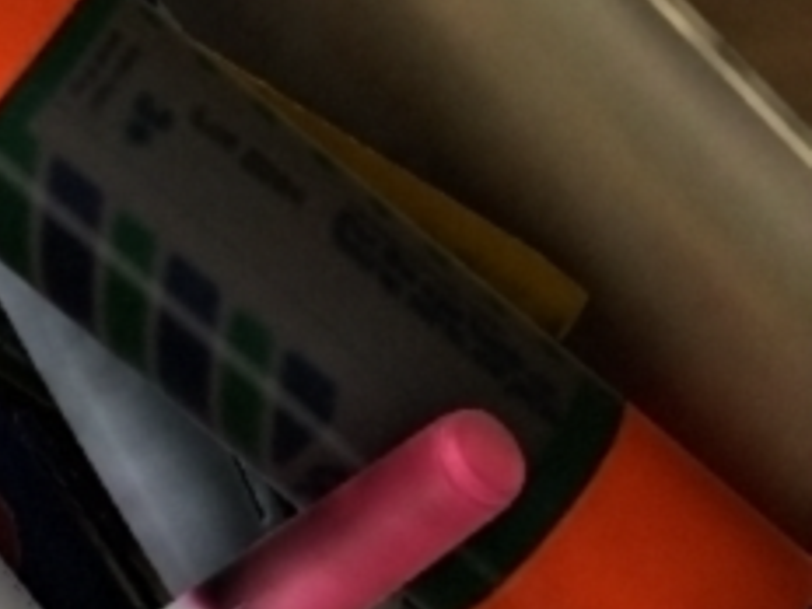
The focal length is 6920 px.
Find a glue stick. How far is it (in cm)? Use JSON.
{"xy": [337, 330], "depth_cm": 60.4}
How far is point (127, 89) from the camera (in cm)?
60.2
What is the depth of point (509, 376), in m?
0.607
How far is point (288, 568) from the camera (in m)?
0.600
